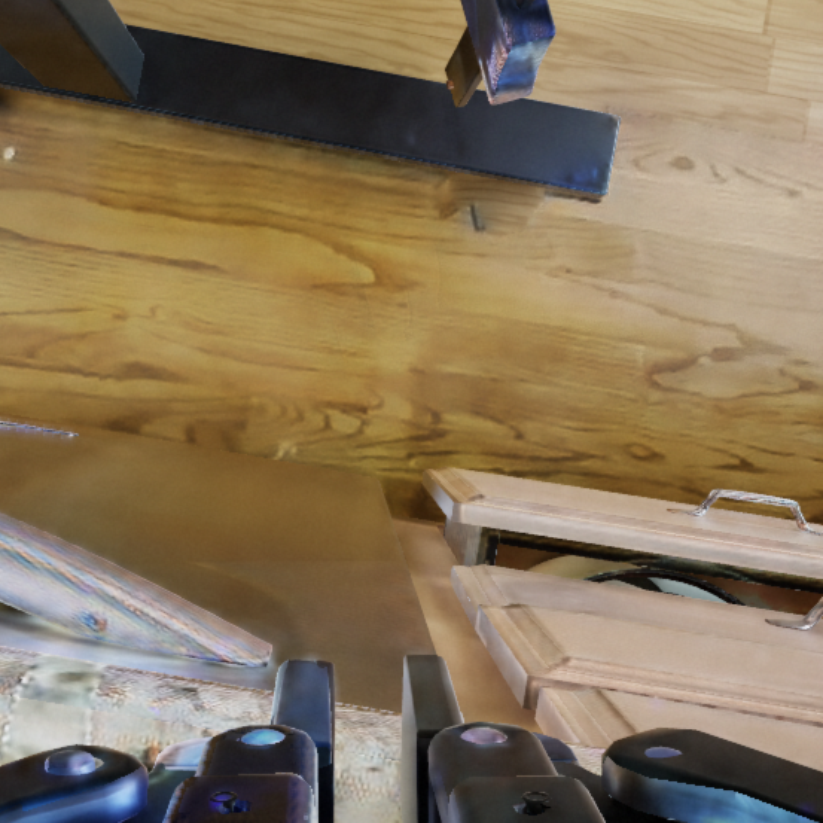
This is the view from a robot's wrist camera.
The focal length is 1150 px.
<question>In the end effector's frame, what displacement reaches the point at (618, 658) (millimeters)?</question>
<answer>right 108 / down 71 / forward 302</answer>
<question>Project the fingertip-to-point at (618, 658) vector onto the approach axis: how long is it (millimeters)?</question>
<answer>302</answer>
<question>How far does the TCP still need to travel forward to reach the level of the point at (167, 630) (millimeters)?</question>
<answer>164</answer>
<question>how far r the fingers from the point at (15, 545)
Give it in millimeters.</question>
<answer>192</answer>
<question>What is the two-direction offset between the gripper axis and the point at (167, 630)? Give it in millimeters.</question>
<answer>left 55 / down 26</answer>
